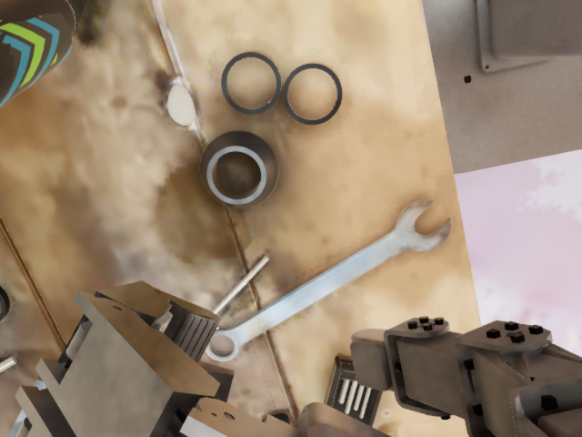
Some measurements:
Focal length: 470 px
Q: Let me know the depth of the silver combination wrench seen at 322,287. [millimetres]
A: 314 millimetres
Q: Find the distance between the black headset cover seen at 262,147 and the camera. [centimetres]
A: 28 centimetres
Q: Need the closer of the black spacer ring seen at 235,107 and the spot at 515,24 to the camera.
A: the black spacer ring seen at 235,107
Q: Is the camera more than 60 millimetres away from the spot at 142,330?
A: yes
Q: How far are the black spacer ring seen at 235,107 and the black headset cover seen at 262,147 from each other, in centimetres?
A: 3 centimetres
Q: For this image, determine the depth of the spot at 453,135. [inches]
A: 33 inches
